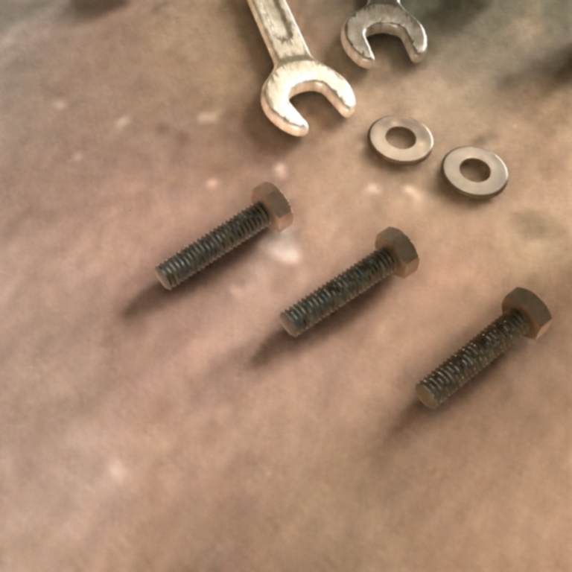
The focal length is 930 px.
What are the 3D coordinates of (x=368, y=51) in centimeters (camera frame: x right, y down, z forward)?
(3.1, -8.8, 35.0)

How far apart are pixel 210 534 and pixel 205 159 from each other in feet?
0.434

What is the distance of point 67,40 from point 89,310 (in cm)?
12.1

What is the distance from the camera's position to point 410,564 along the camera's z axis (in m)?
0.248

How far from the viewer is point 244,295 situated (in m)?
0.292

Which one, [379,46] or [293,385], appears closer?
[293,385]

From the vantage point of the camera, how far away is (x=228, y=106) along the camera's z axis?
1.106 feet

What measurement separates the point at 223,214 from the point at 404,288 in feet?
0.212

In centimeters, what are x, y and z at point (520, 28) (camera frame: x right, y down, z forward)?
(9.4, -10.3, 37.3)

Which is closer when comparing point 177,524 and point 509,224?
point 177,524

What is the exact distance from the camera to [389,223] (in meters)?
0.313

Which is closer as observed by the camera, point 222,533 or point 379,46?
point 222,533

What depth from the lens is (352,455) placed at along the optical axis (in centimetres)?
26.5

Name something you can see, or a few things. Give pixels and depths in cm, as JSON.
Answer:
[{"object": "wrench", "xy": [395, 16], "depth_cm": 36.3}, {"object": "hex bolt", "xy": [339, 288], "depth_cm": 28.4}]

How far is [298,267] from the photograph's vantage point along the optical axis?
0.300 metres

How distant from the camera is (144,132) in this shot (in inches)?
12.88

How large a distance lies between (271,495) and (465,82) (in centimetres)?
18.1

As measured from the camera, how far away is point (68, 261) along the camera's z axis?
29.4 centimetres
